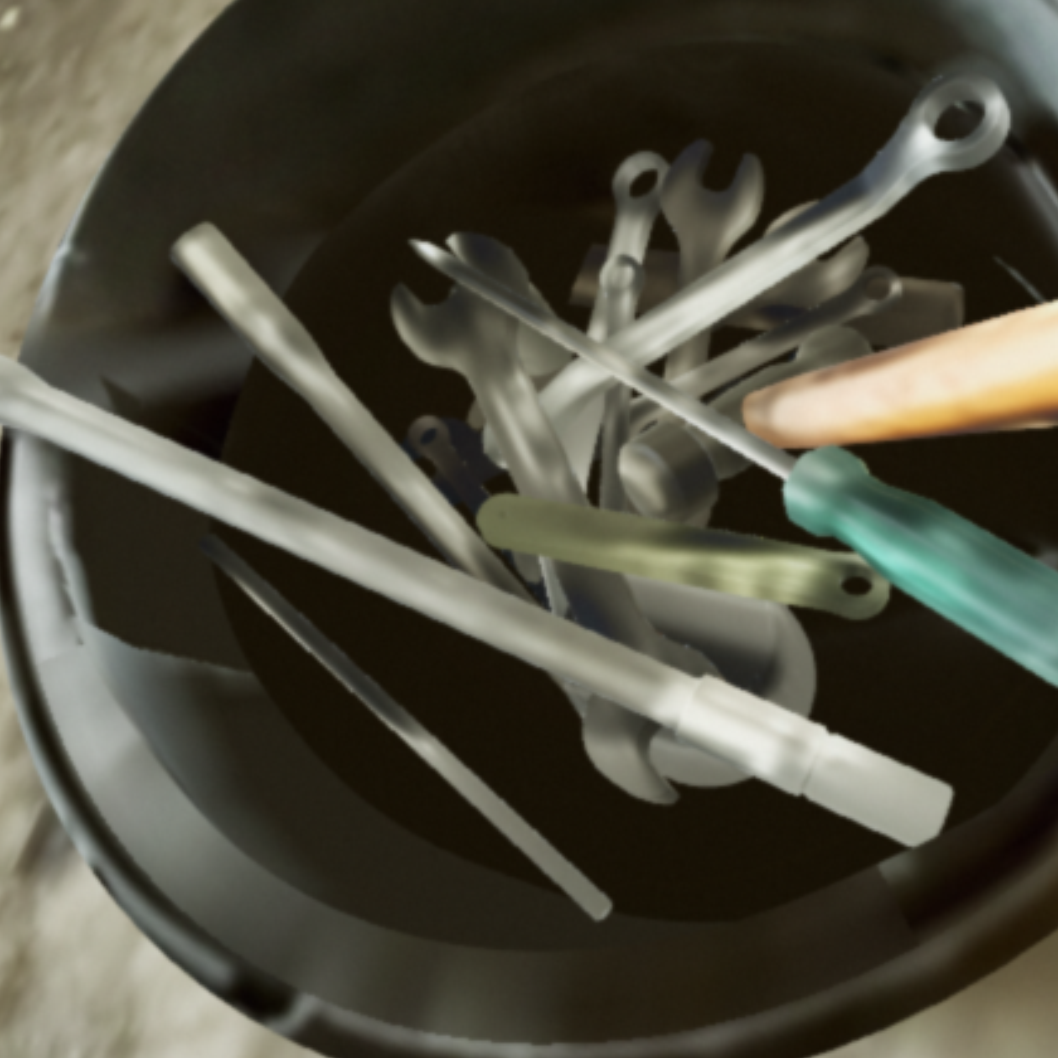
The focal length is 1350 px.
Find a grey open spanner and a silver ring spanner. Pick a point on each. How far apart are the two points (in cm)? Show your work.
Grey open spanner: at (726, 215), depth ≈ 43.1 cm
Silver ring spanner: at (913, 134), depth ≈ 37.3 cm
Offset across the image ≈ 4.9 cm
Depth offset = 43.1 − 37.3 = 5.8 cm
Total distance = √(offset across the image² + depth offset²) = √(4.9² + 5.8²) = 7.6 cm
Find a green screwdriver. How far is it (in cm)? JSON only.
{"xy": [971, 580], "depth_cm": 31.6}
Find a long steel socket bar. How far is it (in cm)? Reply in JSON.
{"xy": [610, 671], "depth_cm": 32.1}
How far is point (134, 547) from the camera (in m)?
0.384
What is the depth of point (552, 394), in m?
0.424
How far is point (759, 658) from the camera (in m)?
0.356
